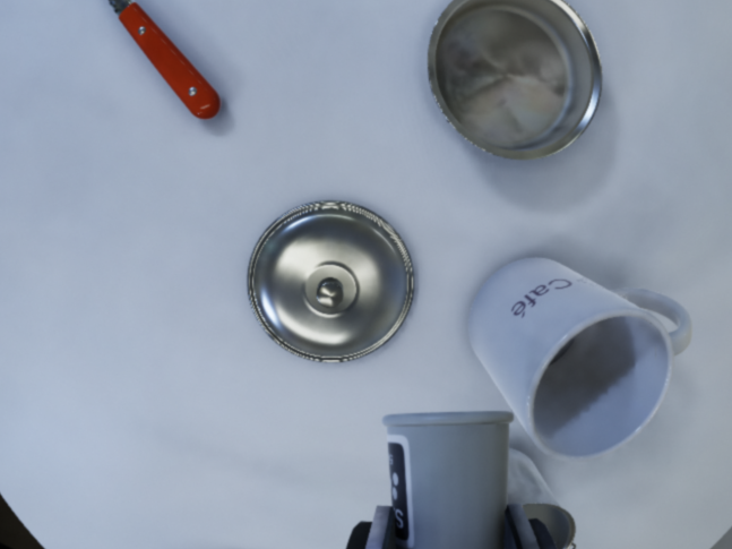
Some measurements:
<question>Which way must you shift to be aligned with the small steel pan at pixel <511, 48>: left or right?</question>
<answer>right</answer>
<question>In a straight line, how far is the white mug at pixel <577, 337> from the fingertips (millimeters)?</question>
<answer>175 mm</answer>
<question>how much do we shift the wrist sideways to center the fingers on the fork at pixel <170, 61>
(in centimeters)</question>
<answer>left by 14 cm</answer>
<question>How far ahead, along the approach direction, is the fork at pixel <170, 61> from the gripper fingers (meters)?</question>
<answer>0.04 m</answer>
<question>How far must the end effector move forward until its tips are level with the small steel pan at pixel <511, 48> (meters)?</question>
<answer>0.09 m</answer>
